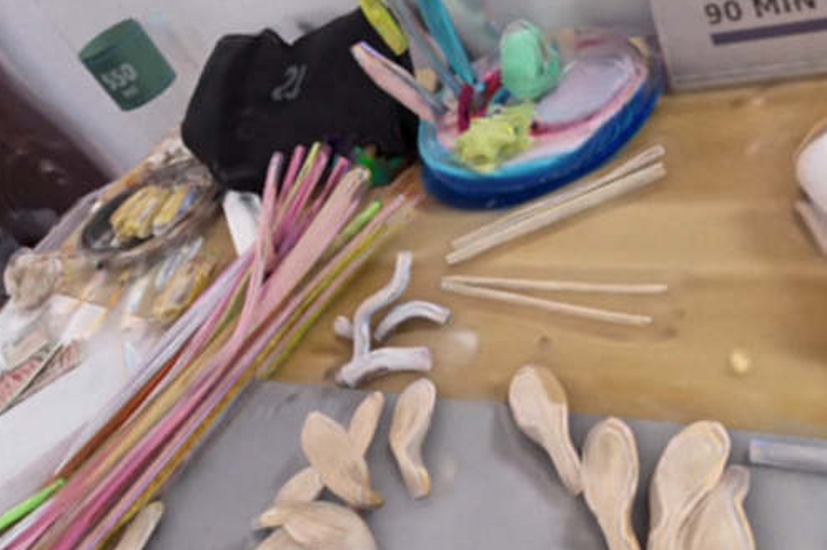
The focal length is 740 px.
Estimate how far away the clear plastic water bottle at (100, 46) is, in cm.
67.7
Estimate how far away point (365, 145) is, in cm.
50.0
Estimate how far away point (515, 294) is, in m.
0.40
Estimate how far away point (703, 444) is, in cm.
28.5
